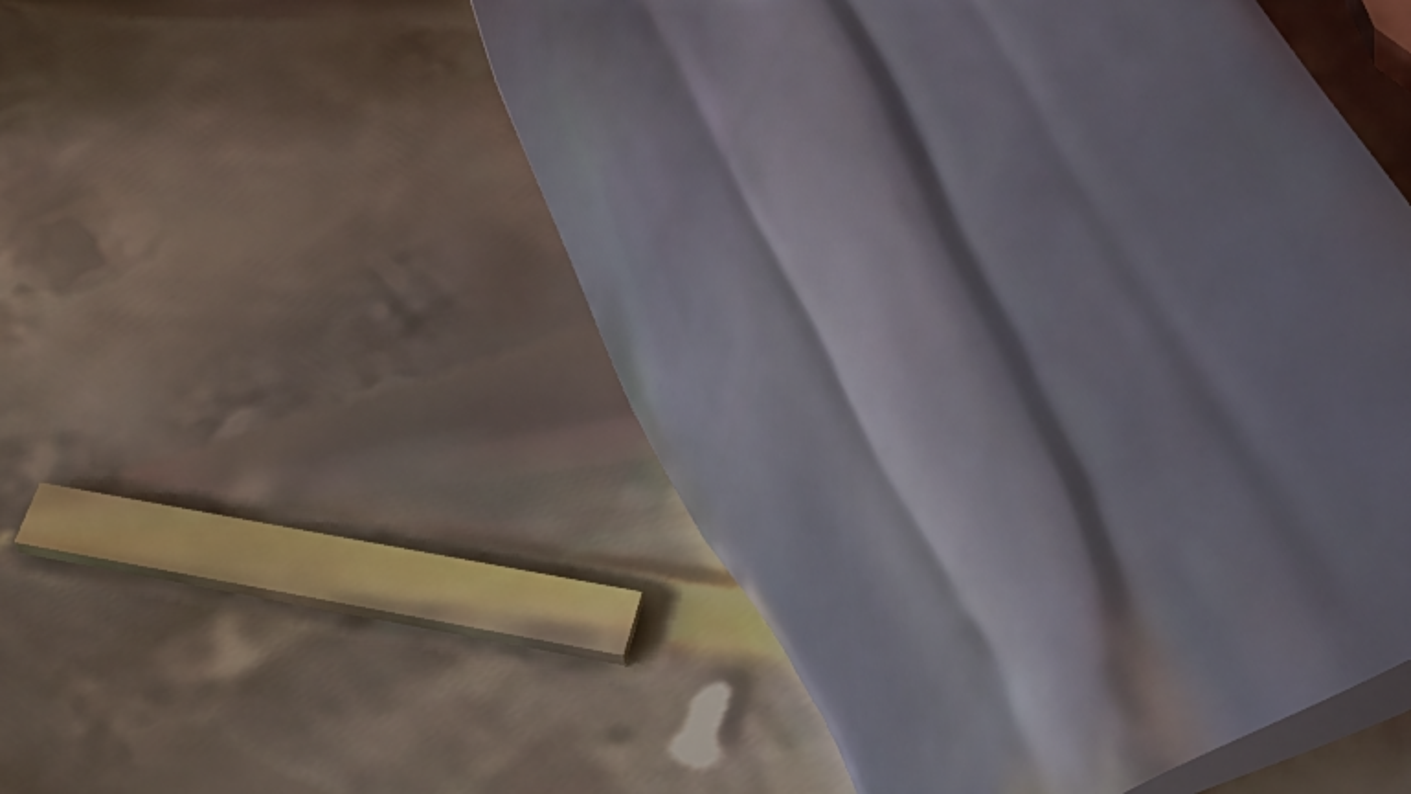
Measured end to end, the pale yellow strip is approximately 18.3 cm.
The camera's distance to the pale yellow strip comes out to 90.4 cm.
